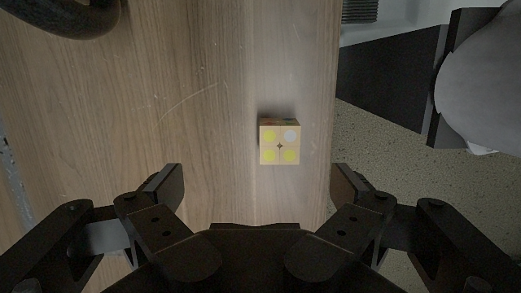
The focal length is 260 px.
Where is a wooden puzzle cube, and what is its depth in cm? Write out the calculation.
Position in the image: (278, 142)
Edge pixels: (259, 141), (300, 141)
Apparent span = 300 - 259 = 41 px
True span ≈ 4.9 cm
Depth = focal length × true span / apparent span = 260 × 4.9 / 41 = 31.1 cm
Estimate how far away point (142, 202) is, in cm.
10.0
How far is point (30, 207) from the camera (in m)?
0.39
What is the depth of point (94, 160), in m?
0.37
